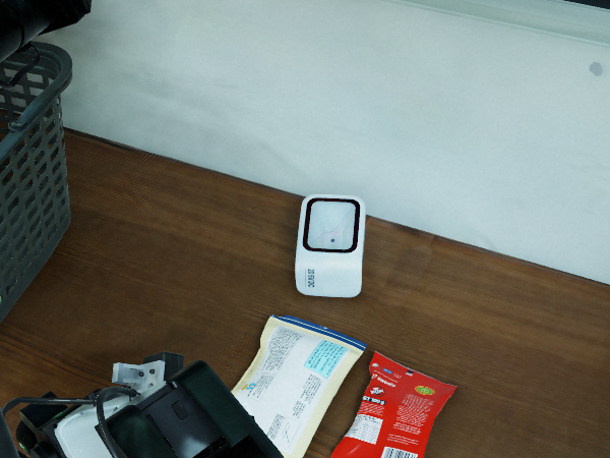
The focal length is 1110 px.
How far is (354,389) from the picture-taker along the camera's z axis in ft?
4.522

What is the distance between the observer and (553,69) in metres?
1.318

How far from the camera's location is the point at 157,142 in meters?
1.729

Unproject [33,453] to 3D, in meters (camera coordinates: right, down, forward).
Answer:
(-0.242, 0.199, 0.985)

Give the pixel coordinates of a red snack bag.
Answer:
(392, 388)

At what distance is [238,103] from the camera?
159.2 cm

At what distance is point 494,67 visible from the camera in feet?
4.443

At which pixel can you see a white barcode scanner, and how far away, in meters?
(342, 246), 1.515 meters

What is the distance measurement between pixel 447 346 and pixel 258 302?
260mm

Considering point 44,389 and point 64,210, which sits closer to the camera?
point 44,389

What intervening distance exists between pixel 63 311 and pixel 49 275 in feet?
0.257

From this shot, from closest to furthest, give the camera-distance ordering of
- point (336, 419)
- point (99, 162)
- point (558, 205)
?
point (336, 419), point (558, 205), point (99, 162)

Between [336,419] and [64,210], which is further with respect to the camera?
[64,210]

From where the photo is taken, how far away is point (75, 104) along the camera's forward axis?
175.9 centimetres

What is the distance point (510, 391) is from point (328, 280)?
10.95 inches

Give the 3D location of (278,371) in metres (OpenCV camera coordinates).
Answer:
(-0.033, 0.174, 1.356)

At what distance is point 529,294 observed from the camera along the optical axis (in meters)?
1.485

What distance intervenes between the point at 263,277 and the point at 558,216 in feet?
1.326

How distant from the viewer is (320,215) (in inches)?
59.84
